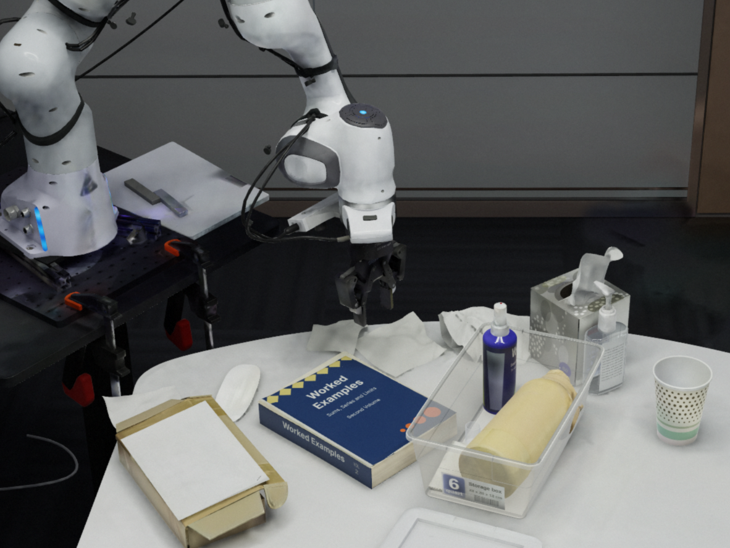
Input: need distance the spot at pixel 61,327 to the patterned paper cup at 676,425
Output: I'd say 94cm.
Input: please estimate depth for the white oval slab at 244,380
Output: 263cm, roughly.
Input: From where this photo was taken, how far away is the patterned paper cup at 676,425?
Output: That's 243cm.
Input: The brown cardboard box at 249,502 — depth?
Output: About 228cm.
Input: What's the 3D distance the spot at pixel 38,2 to the book at 333,410?
Output: I'd say 76cm.
Input: I'd like the distance from the camera to the white rectangular sheet at 180,471.
Output: Maybe 234cm.
Input: Range to the spot at pixel 246,483?
Output: Looks like 230cm.
Input: Distance, the white oval slab at 244,380 to the brown cardboard box at 249,502?
Output: The distance is about 38cm.
